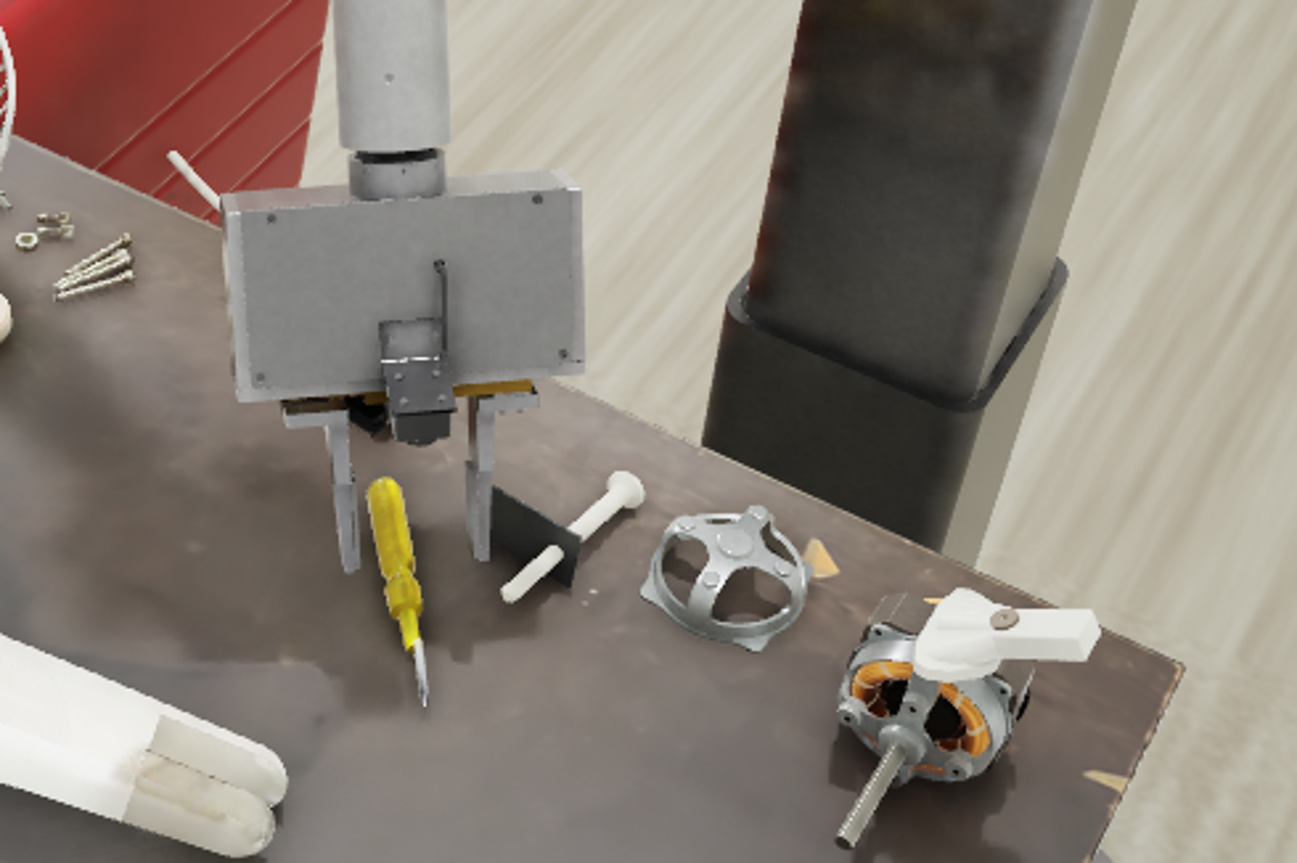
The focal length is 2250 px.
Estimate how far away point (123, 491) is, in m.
1.109
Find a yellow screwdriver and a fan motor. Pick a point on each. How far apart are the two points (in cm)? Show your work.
Yellow screwdriver: pixel (393, 522), depth ~ 107.6 cm
Fan motor: pixel (946, 716), depth ~ 96.9 cm
Gap in the image plane ~ 24.8 cm
Depth gap = 107.6 - 96.9 = 10.7 cm
Distance = sqrt(gap in the image plane**2 + depth gap**2) = sqrt(24.8**2 + 10.7**2) = 27.0 cm
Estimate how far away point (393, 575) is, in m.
1.058
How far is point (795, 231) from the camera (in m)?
1.248
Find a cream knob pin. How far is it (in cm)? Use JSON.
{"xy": [525, 528], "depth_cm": 106.7}
